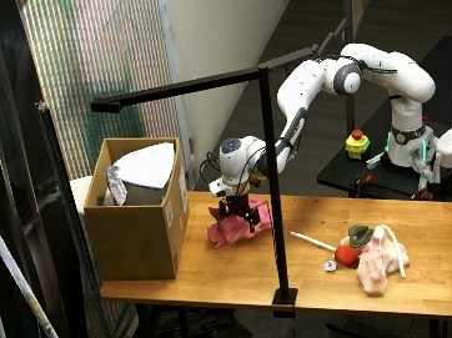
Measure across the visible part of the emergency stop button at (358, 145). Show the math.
True span ≈ 12.0 cm
Endpoints: (358, 129), (358, 161)
Span in pixels = 161 − 129 = 32 px
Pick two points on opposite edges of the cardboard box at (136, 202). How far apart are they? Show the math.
True span ≈ 50.2 cm
Endpoints: (136, 138), (136, 280)
Span in pixels = 280 − 138 = 142 px
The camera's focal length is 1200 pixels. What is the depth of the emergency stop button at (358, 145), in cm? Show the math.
Depth = focal length × true span ÷ span in pixels = 1200 × 12.0 ÷ 32 = 450.0 cm
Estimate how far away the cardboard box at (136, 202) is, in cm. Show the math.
Depth = focal length × true span ÷ span in pixels = 1200 × 50.2 ÷ 142 = 424.2 cm
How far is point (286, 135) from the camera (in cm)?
391.5
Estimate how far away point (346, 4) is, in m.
4.571
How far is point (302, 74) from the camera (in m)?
3.968
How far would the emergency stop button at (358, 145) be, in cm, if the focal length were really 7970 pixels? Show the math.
Depth = focal length × true span ÷ span in pixels = 7970 × 12.0 ÷ 32 = 2988.8 cm
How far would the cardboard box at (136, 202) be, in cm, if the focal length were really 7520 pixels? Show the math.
Depth = focal length × true span ÷ span in pixels = 7520 × 50.2 ÷ 142 = 2658.5 cm
